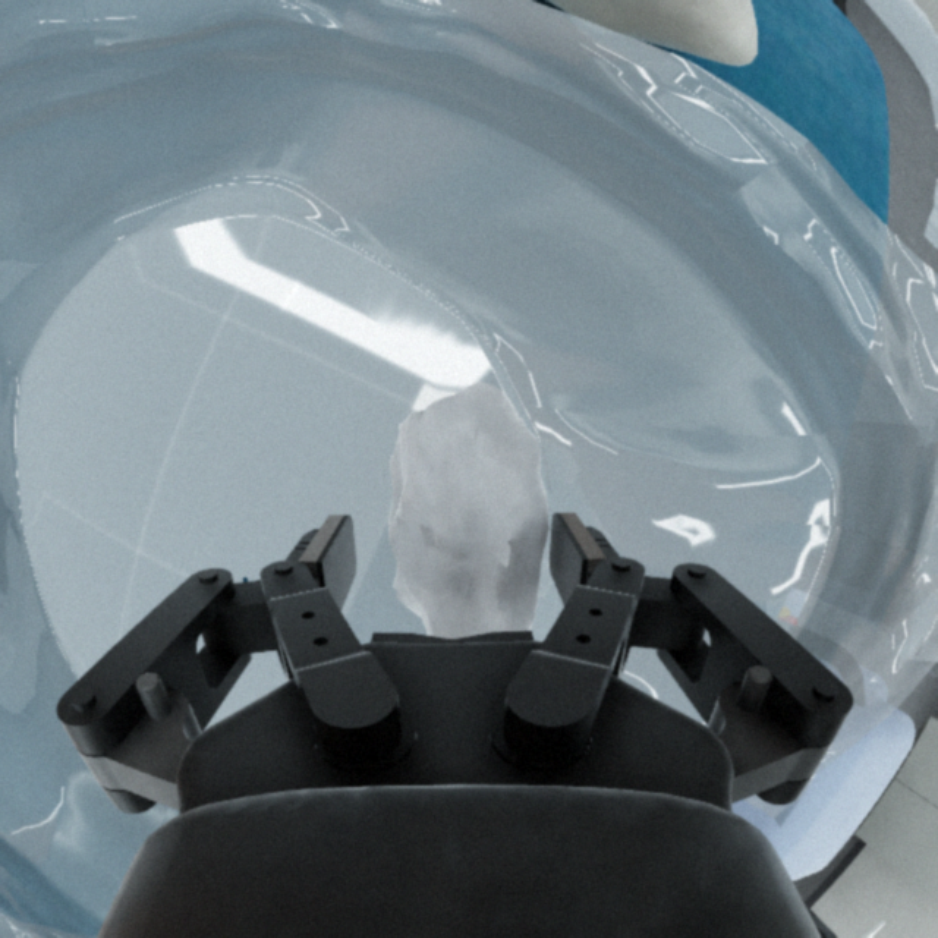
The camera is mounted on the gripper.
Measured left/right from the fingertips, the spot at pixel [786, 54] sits 0.22 m right.
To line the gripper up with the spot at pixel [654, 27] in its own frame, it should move 0.08 m right and 0.19 m up.
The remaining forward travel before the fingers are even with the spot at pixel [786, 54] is 0.10 m.
